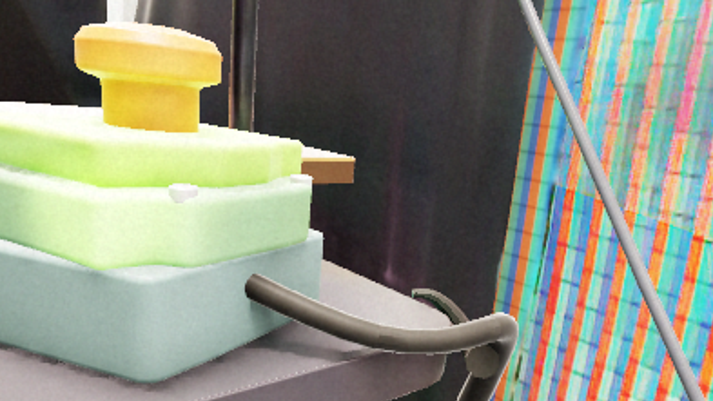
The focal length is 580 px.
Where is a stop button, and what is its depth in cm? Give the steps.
Pixel: (111, 242)
Edges: (116, 21), (154, 382)
Apparent size = sqrt((154 - 116)**2 + (382 - 21)**2) = 363 px
Physical size ~ 9.7 cm
Distance = focal length * physical size / apparent size = 580 * 9.7 / 363 = 15.5 cm
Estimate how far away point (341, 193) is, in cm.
84.3
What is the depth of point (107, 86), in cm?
16.9
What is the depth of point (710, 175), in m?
0.612
